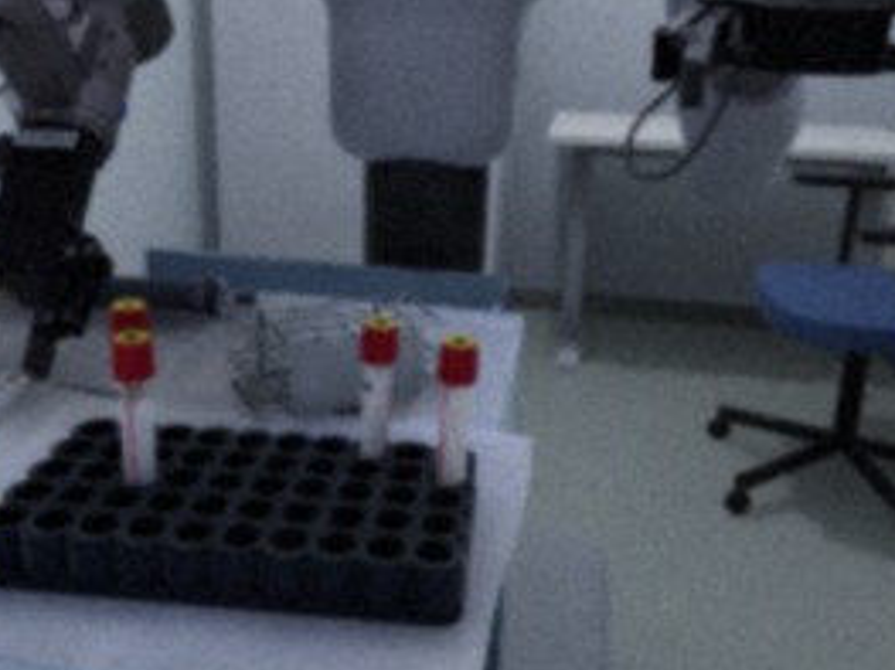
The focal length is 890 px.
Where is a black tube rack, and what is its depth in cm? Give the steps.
Pixel: (304, 505)
Endpoints: (3, 498), (472, 539)
Size in pixels = sqrt((472 - 3)^2 + (539 - 498)^2) = 471 px
Actual size: about 18.7 cm
Distance = focal length * actual size / size in pixels = 890 * 18.7 / 471 = 35.3 cm
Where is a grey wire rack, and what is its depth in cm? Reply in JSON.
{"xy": [311, 375], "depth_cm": 46.8}
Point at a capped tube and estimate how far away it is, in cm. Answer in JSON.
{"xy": [454, 457], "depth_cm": 36.4}
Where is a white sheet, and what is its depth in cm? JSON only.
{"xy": [324, 661], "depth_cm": 30.2}
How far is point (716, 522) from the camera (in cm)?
182.9
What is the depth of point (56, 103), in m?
0.53
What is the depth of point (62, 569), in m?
0.33
